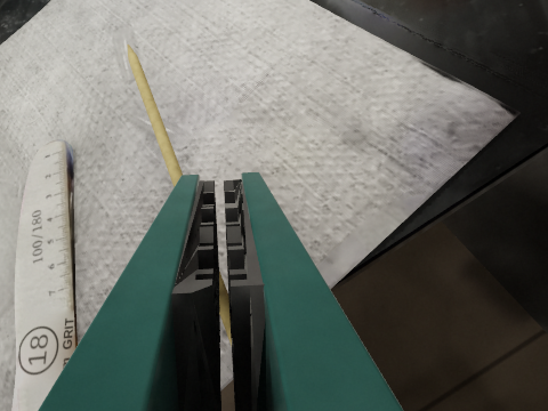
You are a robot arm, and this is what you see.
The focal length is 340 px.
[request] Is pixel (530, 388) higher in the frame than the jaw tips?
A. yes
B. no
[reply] B
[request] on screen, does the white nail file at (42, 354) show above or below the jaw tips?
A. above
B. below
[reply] B
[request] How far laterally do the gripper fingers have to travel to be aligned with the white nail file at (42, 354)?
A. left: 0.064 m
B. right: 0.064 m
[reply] A
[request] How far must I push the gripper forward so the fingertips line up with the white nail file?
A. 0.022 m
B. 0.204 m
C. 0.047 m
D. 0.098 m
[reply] A
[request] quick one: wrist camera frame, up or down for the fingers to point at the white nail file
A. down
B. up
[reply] A
